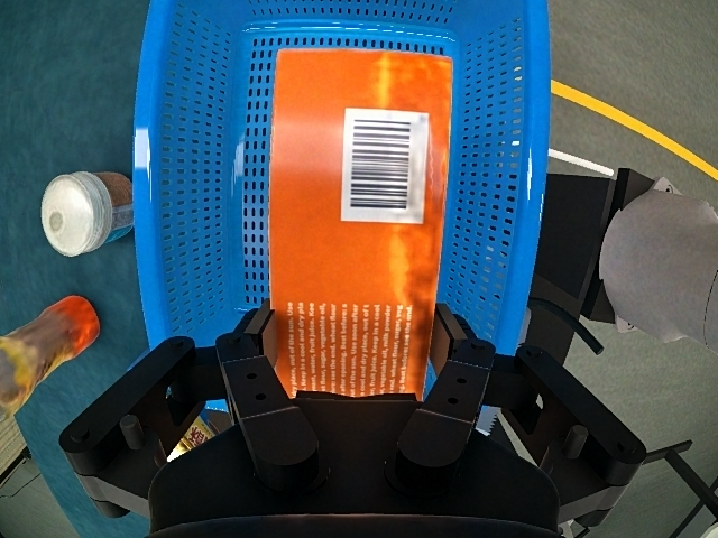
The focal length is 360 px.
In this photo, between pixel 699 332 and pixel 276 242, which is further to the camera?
pixel 699 332

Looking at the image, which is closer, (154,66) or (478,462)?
(478,462)

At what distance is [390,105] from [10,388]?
349 mm

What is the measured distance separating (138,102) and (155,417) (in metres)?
0.200

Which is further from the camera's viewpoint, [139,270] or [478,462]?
[139,270]

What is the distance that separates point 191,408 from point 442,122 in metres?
0.129

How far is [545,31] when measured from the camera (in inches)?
6.91

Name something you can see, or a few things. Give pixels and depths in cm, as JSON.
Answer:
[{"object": "clear drink bottle", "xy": [46, 353], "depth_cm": 24.2}, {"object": "orange box", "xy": [383, 234], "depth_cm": 12.9}, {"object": "blue basket", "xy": [477, 19], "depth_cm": 22.6}]

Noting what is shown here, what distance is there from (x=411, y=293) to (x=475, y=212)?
15.6 cm

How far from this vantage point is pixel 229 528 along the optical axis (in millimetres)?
26

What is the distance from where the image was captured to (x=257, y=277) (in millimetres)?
321

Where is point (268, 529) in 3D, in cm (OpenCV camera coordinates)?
(-0.8, 2.3, 2.5)

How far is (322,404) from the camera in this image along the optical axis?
8.2 cm

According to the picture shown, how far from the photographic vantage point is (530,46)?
180 millimetres

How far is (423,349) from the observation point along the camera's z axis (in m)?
0.141

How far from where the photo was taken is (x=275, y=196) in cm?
12.4

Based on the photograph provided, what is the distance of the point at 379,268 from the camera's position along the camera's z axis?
0.434 ft

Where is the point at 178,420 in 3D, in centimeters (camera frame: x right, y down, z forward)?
(-5.6, 4.7, 9.4)
